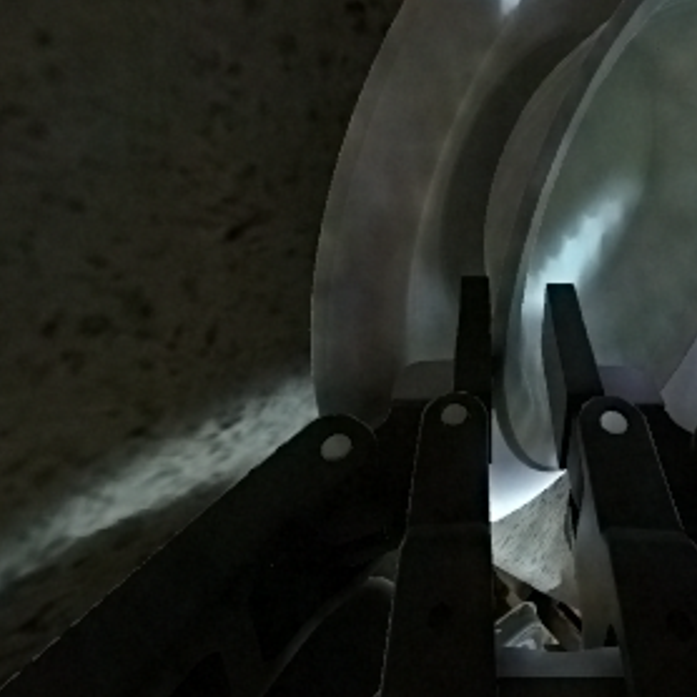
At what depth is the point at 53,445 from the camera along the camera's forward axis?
129 millimetres

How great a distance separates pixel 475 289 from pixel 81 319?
8.0 centimetres

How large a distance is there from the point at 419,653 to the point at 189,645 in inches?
1.15

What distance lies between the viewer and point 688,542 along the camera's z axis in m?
0.06

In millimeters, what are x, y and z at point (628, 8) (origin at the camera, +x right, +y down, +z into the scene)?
(54, -65, 66)

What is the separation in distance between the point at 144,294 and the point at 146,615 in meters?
0.06

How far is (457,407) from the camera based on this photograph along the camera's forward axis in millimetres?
89

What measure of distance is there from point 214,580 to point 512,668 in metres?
0.04

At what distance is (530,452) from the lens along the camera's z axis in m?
0.14

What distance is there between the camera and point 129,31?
8.5cm

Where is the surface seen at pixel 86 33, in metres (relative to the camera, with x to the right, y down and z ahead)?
(-0.043, -0.054, 0.083)

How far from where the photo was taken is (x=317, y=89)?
0.10 metres

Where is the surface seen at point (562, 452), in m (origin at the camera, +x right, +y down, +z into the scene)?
(0.045, 0.019, 0.099)

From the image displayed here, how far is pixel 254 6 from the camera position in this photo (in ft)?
0.29

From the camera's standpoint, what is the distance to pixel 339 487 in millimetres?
85

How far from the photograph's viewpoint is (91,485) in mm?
139
